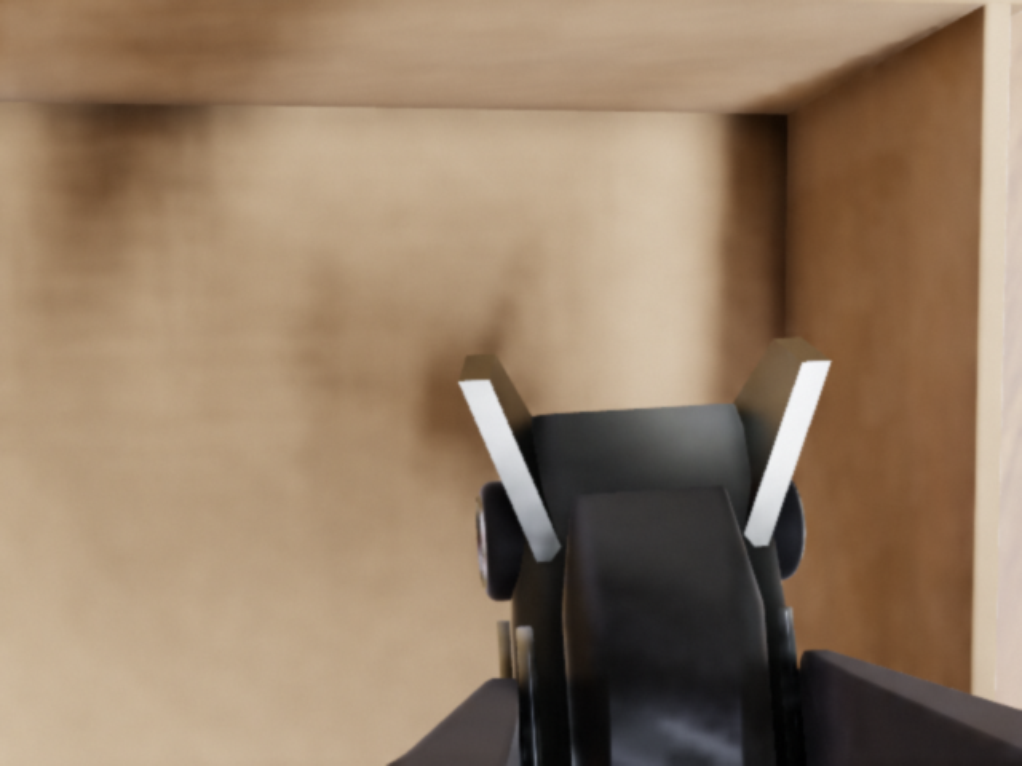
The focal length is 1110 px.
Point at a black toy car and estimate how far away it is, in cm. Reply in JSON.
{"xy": [604, 594], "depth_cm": 9.7}
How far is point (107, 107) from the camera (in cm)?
17.1
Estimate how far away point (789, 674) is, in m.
0.103
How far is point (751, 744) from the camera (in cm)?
9.6
